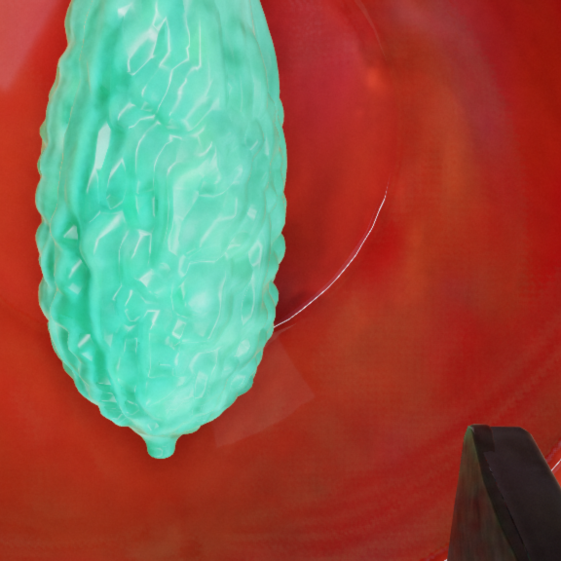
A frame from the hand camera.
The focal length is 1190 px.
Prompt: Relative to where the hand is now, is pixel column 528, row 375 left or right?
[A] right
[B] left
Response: [A] right

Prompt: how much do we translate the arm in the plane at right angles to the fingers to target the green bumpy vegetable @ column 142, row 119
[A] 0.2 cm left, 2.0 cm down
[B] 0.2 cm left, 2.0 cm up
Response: [B] 0.2 cm left, 2.0 cm up

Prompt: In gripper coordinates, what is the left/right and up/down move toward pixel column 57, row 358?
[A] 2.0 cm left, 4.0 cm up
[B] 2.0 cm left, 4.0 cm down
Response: [B] 2.0 cm left, 4.0 cm down

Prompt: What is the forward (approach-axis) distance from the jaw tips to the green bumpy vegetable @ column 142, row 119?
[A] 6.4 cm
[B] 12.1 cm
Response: [A] 6.4 cm

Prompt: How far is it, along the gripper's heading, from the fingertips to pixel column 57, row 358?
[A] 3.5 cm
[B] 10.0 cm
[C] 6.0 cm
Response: [B] 10.0 cm

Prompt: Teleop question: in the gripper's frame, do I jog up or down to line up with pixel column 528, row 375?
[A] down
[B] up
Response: [A] down

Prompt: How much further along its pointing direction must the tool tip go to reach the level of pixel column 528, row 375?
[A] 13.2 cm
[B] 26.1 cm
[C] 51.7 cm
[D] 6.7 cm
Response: [D] 6.7 cm

